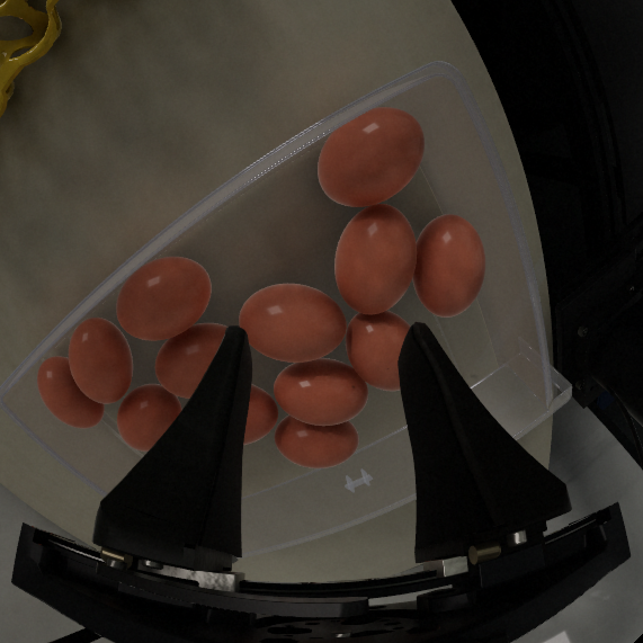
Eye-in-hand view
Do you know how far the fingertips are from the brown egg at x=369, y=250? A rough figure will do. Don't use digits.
six centimetres
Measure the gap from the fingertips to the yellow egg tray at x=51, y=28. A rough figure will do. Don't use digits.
twenty centimetres
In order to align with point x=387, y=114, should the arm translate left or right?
right
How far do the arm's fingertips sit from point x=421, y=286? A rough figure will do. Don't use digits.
eight centimetres
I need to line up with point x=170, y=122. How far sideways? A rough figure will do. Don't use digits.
eight centimetres to the left
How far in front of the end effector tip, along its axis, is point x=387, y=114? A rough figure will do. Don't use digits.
seven centimetres
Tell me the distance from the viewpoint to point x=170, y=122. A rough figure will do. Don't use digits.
fifteen centimetres
